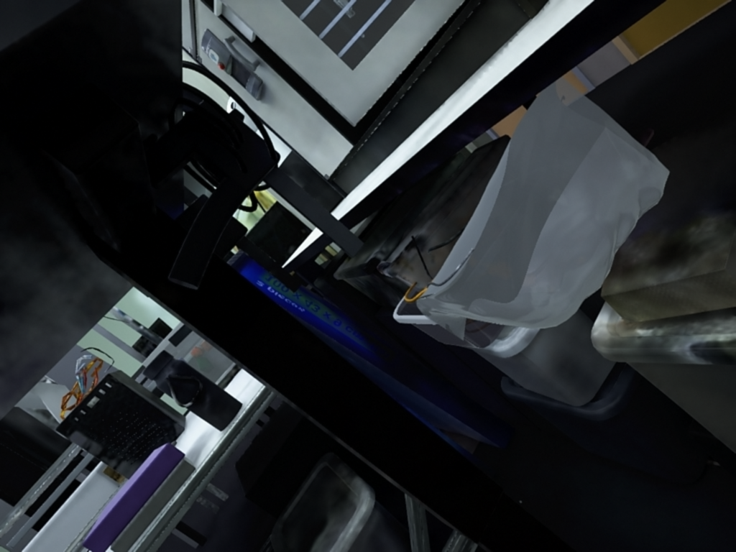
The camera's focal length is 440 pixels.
1. depth from camera for the spot at pixel [84, 184]
I need it in centimeters. Just the number.
25.8
2. Is it more than 67 centimeters from the camera to the spot at pixel [49, 236]?
No
3. How far is the translucent bag located at [552, 173] from where the picture was taken? I need it in centimeters. Just the number.
41.3
4. is the purple box located at [136, 496] nearer to camera compared to the spot at pixel [382, 375]
Yes
5. Can you estimate how far the translucent bag located at [552, 173] is from the purple box located at [136, 496]? I need it in centimeters. Just the number.
106.8
